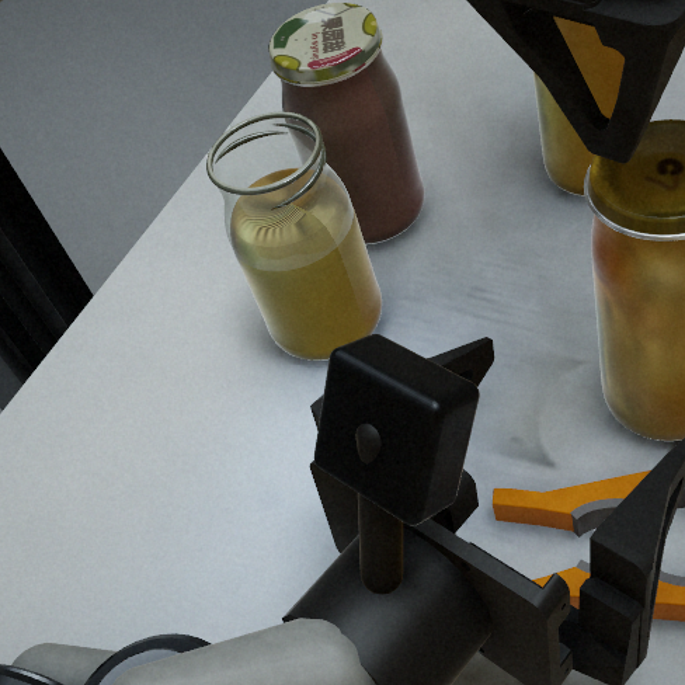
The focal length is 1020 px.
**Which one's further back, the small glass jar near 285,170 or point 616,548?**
The farther one is the small glass jar near 285,170.

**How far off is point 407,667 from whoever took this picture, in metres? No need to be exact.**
Roughly 0.33 meters from the viewpoint.

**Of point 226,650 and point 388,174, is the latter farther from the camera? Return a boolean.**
True

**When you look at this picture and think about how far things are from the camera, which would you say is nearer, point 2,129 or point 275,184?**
Point 275,184 sits closer.

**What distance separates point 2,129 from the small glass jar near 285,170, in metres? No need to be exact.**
Approximately 1.77 meters.

